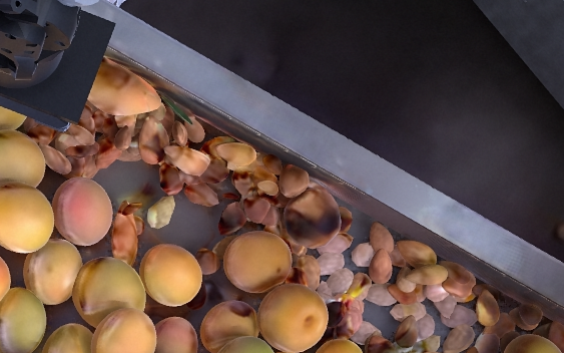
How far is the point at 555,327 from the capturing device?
5.098 ft

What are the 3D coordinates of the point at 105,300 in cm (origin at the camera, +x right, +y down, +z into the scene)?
(-10.9, 7.7, 152.0)

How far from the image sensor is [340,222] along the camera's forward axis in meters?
1.557

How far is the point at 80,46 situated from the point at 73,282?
174mm

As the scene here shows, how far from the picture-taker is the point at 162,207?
1566 mm

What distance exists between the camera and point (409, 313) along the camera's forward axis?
1563 mm

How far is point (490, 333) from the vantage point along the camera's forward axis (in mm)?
1566

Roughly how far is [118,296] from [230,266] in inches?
2.92

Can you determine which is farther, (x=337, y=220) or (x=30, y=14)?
(x=337, y=220)

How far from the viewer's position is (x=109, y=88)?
1.550m

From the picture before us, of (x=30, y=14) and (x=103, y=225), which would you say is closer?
(x=30, y=14)

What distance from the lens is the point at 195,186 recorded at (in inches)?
61.72

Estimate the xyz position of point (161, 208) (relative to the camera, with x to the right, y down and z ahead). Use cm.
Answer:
(-7.7, 2.0, 156.6)

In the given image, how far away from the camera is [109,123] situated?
1.567 m

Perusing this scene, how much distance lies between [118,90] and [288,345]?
19.4 cm

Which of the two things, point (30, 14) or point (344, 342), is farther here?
point (344, 342)

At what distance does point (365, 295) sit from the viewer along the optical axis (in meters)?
1.566

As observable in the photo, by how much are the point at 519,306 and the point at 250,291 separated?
0.171 meters

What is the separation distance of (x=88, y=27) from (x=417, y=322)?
0.298m

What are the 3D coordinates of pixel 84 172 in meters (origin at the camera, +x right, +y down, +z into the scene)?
(-0.126, -0.002, 1.570)

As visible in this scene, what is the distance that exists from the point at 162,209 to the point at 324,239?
0.106 meters
